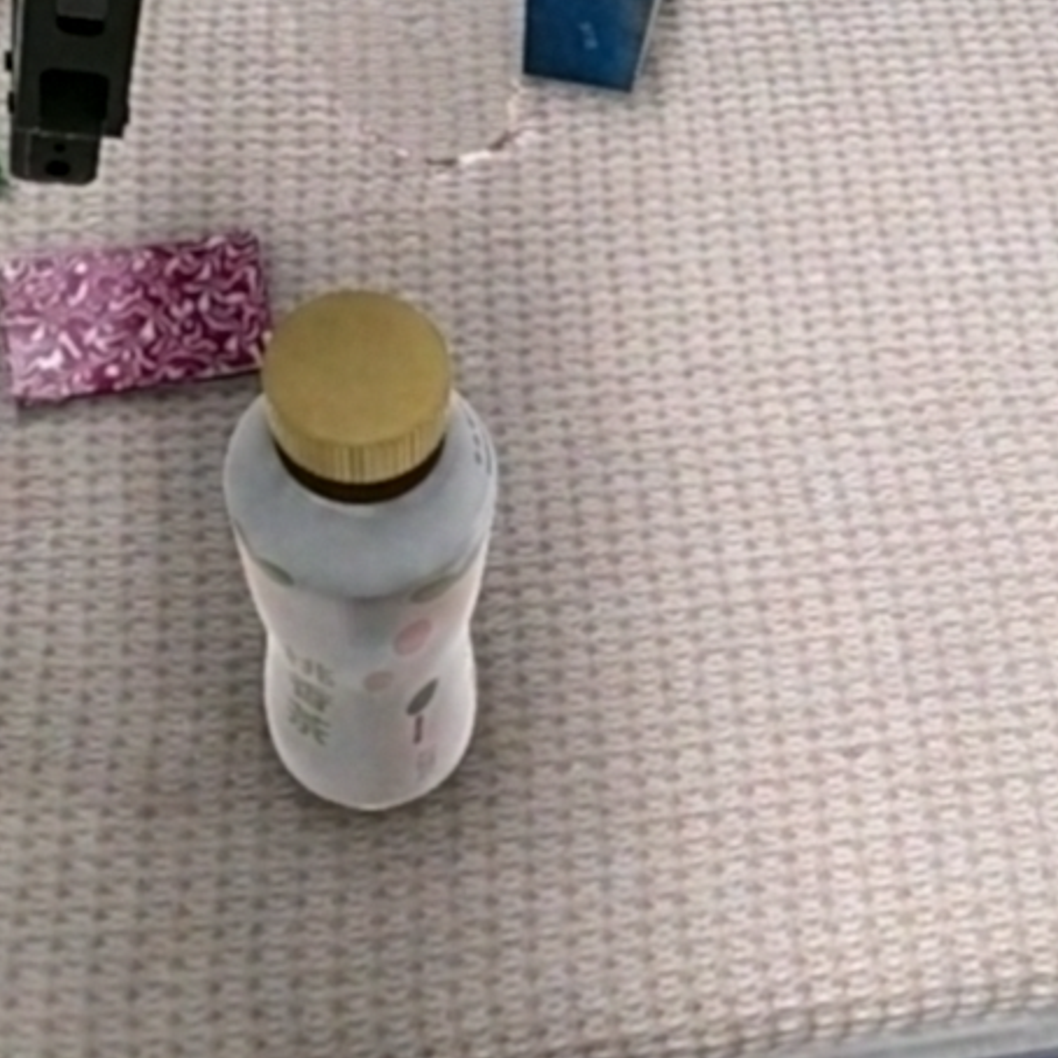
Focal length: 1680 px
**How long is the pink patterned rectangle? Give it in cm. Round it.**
9

